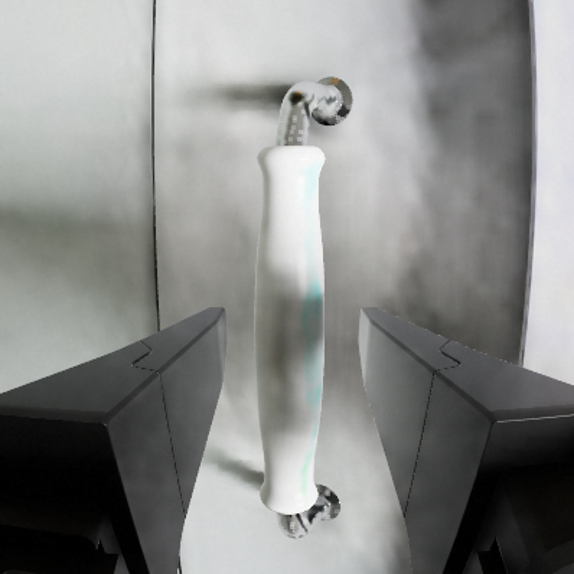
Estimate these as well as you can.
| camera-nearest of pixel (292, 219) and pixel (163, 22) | Pixel (292, 219) |
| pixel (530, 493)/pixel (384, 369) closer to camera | Pixel (530, 493) |
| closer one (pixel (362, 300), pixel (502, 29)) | Pixel (502, 29) |
